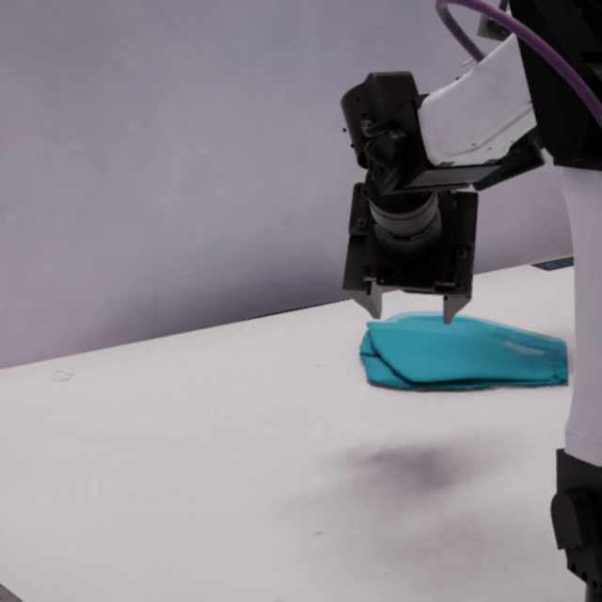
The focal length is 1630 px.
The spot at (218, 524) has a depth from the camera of 134cm.
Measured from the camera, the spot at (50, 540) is 130cm away.
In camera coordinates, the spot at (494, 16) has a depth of 100cm.
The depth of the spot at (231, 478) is 143cm.
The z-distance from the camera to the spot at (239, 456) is 148cm.
